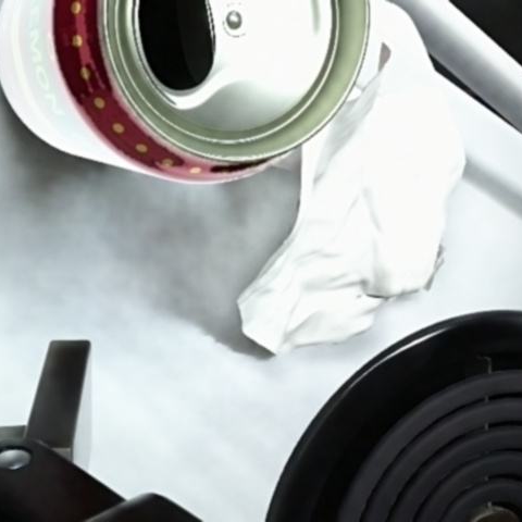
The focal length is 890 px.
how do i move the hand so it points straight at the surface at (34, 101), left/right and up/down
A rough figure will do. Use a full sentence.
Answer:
You point straight at the surface at (34, 101) after moving 6 cm to the left and 4 cm up.
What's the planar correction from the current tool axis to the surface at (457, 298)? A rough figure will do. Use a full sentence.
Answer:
Move the gripper 8 cm to the right and 5 cm down.
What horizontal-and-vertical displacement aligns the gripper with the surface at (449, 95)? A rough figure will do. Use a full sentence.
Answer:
The planar move that aligns the end effector with the surface at (449, 95) is 7 cm to the right and 3 cm up.
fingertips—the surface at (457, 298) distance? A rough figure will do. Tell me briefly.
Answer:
The surface at (457, 298) sits 19 cm from the gripper's fingertips.
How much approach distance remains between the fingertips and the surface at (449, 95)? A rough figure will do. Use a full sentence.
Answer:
The forward distance from the fingertips along the tool axis to the surface at (449, 95) is 16 cm.
